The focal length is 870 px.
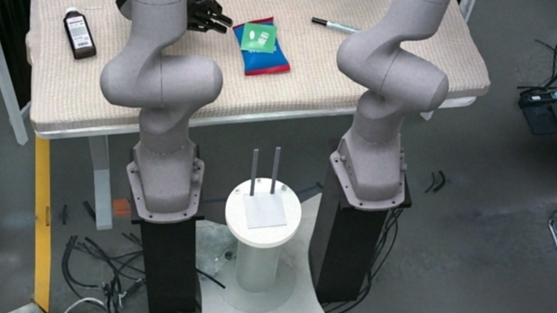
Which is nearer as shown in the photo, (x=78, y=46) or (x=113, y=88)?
(x=113, y=88)

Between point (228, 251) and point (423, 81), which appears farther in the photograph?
point (228, 251)

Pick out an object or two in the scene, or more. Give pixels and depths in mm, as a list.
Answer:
- brown bottle [74, 33]: 2285 mm
- green flat packet [254, 41]: 2307 mm

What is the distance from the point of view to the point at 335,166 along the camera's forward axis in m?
2.131

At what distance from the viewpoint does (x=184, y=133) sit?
193.5cm

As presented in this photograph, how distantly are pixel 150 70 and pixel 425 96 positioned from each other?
0.576 metres

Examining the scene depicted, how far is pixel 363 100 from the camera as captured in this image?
1978 mm

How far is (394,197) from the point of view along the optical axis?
2093 millimetres

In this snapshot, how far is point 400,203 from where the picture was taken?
2090mm

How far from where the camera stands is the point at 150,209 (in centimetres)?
200.8

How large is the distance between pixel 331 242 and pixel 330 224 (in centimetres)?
7.1

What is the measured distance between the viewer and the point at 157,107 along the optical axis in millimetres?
1894

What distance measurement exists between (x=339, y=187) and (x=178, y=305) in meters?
0.760

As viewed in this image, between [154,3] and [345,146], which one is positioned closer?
[154,3]

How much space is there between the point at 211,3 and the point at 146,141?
1.548 ft

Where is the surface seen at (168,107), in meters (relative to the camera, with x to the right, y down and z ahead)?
(-0.232, -0.103, 1.823)

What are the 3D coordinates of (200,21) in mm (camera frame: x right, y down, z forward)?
(-204, -355, 2268)

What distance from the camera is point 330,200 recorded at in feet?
7.567
